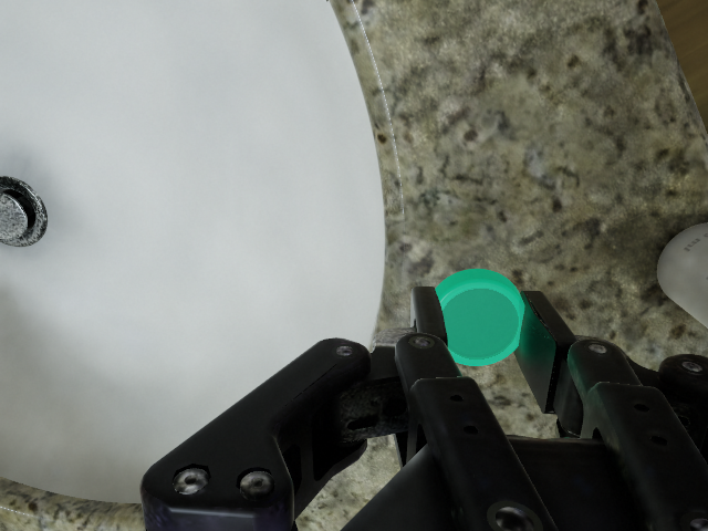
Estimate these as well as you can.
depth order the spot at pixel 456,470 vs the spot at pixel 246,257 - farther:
The spot at pixel 246,257
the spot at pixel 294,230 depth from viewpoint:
13.1 inches
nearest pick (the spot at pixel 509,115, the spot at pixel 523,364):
The spot at pixel 523,364
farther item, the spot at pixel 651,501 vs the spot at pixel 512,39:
The spot at pixel 512,39
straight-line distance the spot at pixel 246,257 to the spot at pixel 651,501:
12.4 inches
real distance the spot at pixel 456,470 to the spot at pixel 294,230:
10.5 inches
